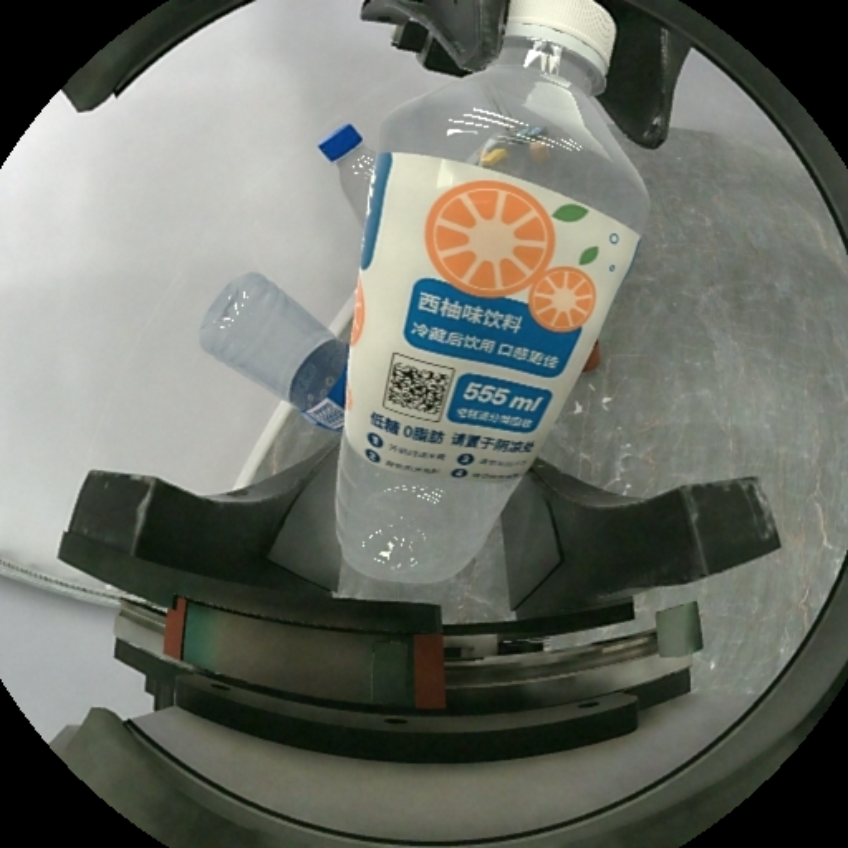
left shift needed to align gripper with the blue bottle cap at pixel column 330, row 141?
yes
How far to go forward till I'm level with the blue bottle cap at pixel column 330, row 141?
6.8 inches
